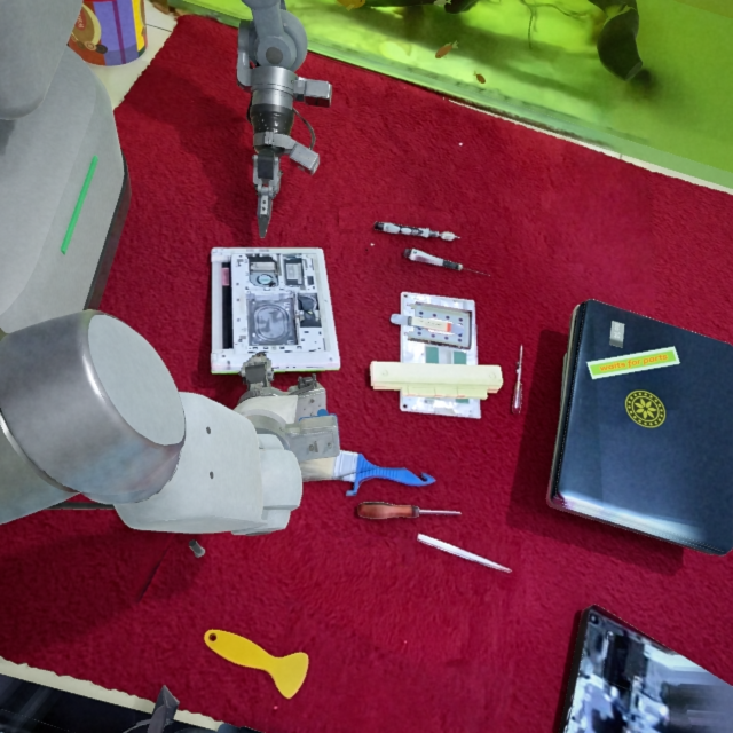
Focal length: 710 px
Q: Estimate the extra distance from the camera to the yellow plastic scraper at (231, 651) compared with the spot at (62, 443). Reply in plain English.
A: How much farther the yellow plastic scraper at (231, 651) is than the spot at (62, 443) from the camera: 508 mm.
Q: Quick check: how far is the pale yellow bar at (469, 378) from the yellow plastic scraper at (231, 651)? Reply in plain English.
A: The direct distance between the pale yellow bar at (469, 378) and the yellow plastic scraper at (231, 651) works out to 501 mm.
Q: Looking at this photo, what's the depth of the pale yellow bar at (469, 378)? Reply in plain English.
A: The pale yellow bar at (469, 378) sits 1064 mm from the camera.
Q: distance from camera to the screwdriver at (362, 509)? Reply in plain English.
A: The screwdriver at (362, 509) sits 940 mm from the camera.
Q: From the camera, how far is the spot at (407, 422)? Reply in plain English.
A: The z-distance from the camera to the spot at (407, 422) is 1039 mm.
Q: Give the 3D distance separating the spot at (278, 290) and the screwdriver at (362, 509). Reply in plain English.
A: The spot at (278, 290) and the screwdriver at (362, 509) sit about 359 mm from each other.
